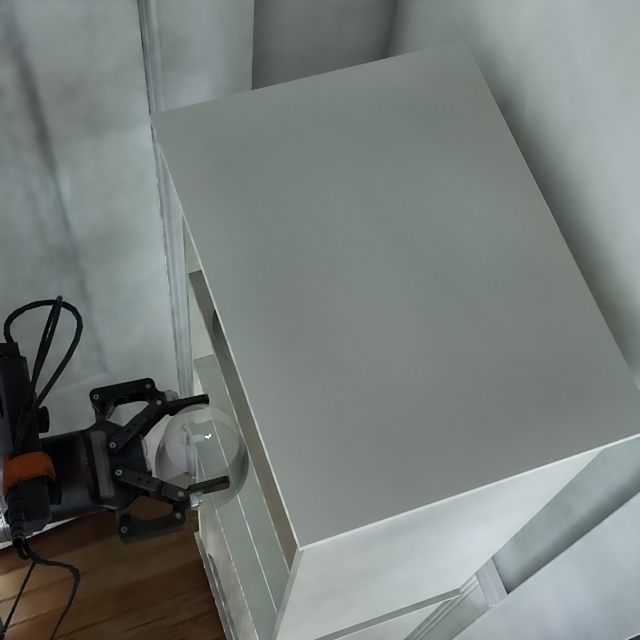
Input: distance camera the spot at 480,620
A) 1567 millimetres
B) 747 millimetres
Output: A)
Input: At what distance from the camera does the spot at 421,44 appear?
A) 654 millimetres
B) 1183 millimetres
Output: B)
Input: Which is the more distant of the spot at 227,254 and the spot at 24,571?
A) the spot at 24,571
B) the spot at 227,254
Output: A)
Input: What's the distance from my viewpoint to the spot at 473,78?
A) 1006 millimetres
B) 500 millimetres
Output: A)
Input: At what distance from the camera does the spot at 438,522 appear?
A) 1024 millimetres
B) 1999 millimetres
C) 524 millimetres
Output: A)
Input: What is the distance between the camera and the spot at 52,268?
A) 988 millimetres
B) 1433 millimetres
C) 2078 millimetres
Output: B)
